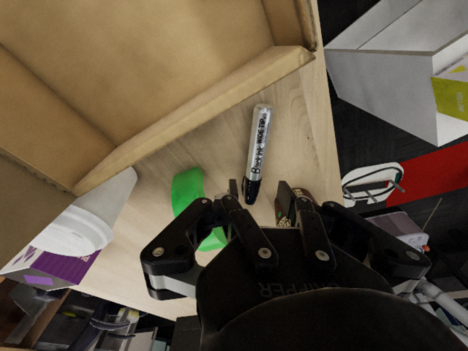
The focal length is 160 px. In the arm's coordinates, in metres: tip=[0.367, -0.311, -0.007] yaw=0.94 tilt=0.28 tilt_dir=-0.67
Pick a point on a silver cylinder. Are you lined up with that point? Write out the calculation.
Silver cylinder: pixel (261, 145)
Where the gripper would land: (253, 168)
Offset right in the picture ≈ 0.005 m
Offset up in the picture ≈ 0.031 m
Picture right, in the arm's axes = (cos(yaw), sin(yaw)) = (cos(0.94), sin(0.94)) = (0.590, 0.808)
Picture up, in the arm's axes = (-sin(yaw), cos(yaw)) = (-0.808, 0.590)
Move = offset right * picture right + offset up * picture up = 0.005 * (0.590, 0.808) + 0.031 * (-0.808, 0.590) = (-0.022, 0.022) m
Goal = tip + move = (0.367, -0.311) + (-0.022, 0.022) = (0.345, -0.289) m
Distance to move = sqrt((-0.022)^2 + 0.022^2) = 0.031 m
Lined up (within 0.02 m)? 0.031 >= 0.02, so no
